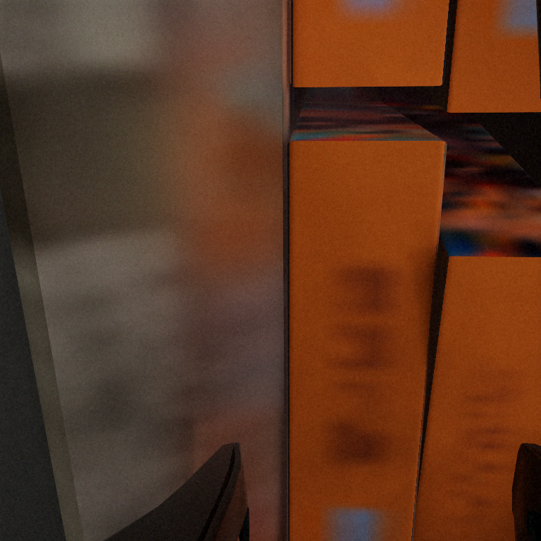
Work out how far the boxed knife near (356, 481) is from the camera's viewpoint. 12.8 cm
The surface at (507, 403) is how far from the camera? 11.9 cm
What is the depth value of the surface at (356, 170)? 10.6 cm
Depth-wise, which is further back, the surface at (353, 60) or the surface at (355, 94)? the surface at (355, 94)
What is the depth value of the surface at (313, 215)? 11.0 cm
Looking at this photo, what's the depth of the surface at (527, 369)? 11.5 cm
